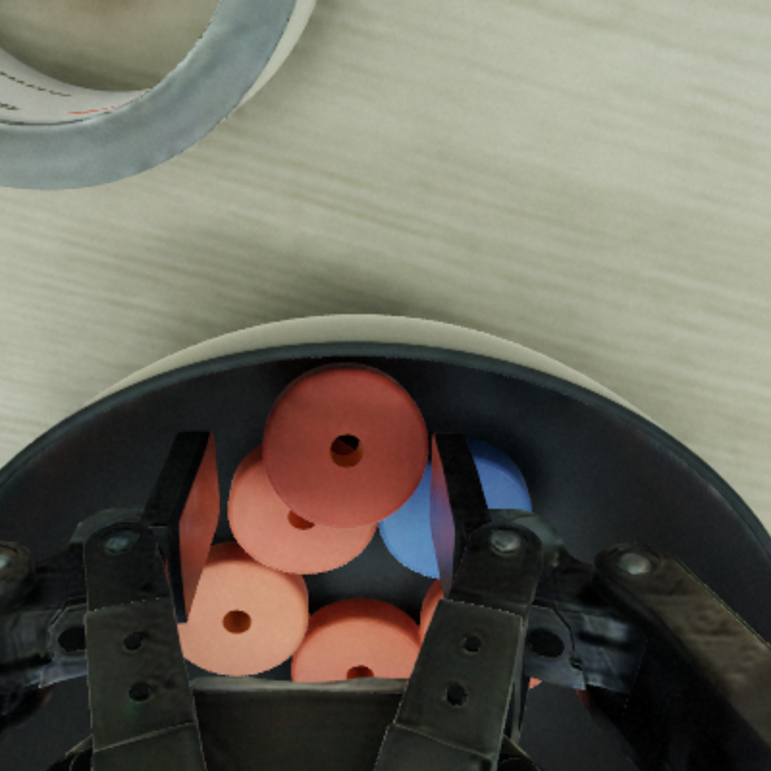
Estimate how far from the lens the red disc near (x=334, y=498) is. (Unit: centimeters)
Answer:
18.7 cm
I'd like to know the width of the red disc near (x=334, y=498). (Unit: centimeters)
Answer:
3.6 cm
